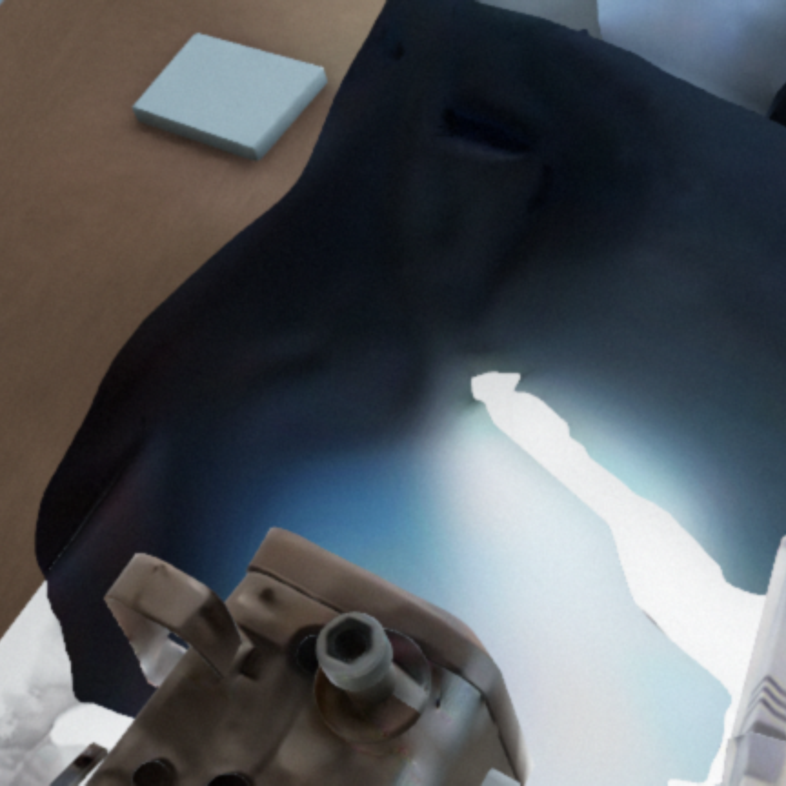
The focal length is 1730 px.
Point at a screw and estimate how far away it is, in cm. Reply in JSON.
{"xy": [350, 650], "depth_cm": 38.1}
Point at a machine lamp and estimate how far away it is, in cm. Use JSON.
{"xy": [765, 748], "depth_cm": 45.4}
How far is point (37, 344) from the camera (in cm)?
99.7
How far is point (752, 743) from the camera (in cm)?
45.3
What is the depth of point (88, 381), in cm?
98.3
